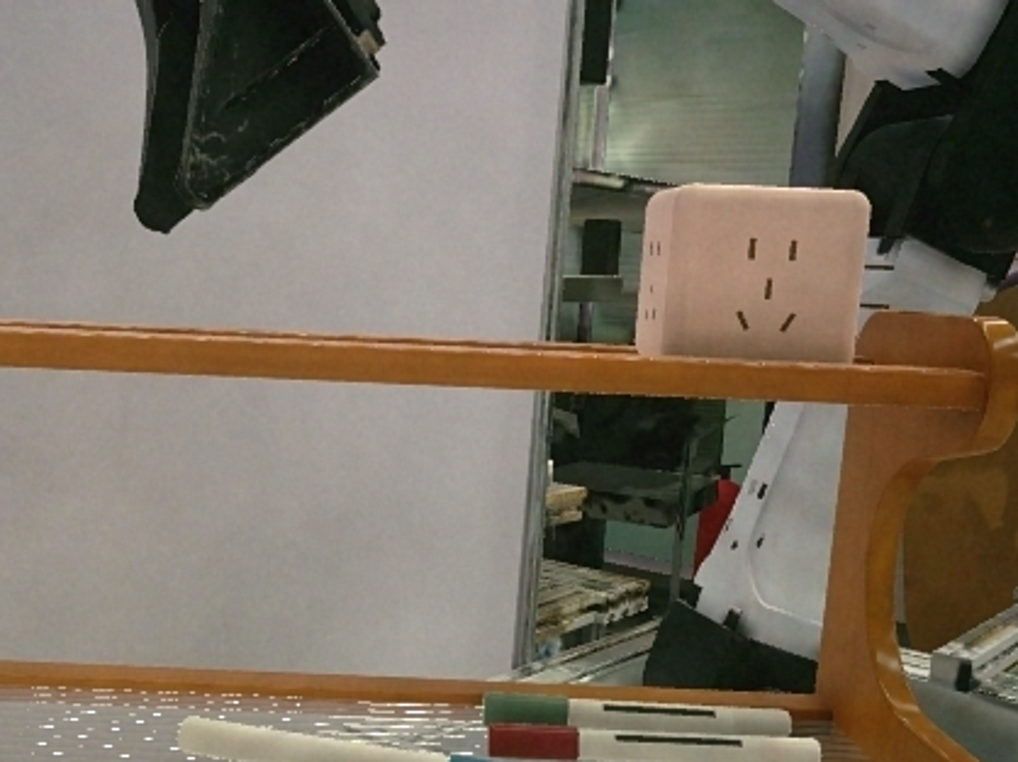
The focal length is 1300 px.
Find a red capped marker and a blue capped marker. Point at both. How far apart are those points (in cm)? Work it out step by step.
Red capped marker: pixel (619, 746), depth: about 43.8 cm
Blue capped marker: pixel (210, 746), depth: about 42.6 cm
Gap across the image: about 13.6 cm
Depth gap = 43.8 - 42.6 = 1.2 cm
Straight-line distance = sqrt(gap across the image^2 + depth gap^2) = sqrt(13.6^2 + 1.2^2) = 13.7 cm
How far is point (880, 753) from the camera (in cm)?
45.0
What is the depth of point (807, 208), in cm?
39.8
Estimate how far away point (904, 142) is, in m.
0.60
